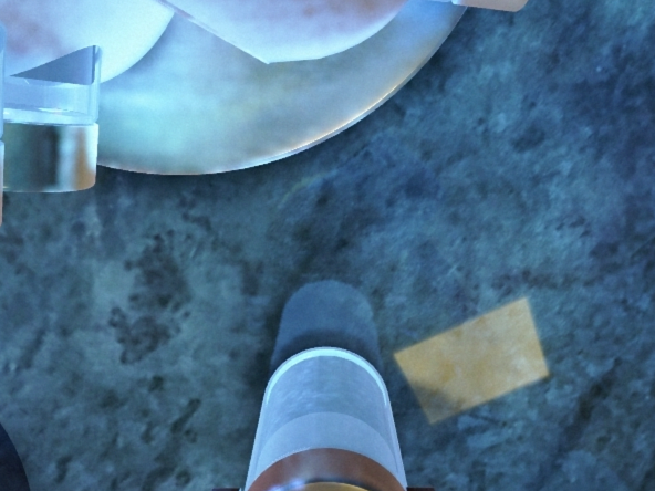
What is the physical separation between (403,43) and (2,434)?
0.625 ft

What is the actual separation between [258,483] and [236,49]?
12.0 centimetres

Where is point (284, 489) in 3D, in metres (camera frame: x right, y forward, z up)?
(-0.009, 0.164, -0.053)

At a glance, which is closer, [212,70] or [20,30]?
[20,30]

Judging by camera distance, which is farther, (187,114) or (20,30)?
(187,114)

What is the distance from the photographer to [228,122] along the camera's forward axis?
0.225 m

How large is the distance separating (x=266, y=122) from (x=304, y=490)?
0.108m

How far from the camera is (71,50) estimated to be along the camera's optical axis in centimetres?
16.5

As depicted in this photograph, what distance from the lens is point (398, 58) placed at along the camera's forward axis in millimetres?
222

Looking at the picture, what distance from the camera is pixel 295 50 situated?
0.171 m

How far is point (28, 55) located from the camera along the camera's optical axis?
0.149 meters

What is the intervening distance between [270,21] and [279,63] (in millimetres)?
117

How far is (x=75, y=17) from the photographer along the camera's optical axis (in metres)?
0.150

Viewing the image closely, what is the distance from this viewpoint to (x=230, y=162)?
0.228 meters

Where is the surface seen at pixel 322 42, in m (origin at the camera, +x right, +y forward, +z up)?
(-0.001, 0.164, 0.043)

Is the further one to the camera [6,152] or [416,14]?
[416,14]

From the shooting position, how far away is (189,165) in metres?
0.228
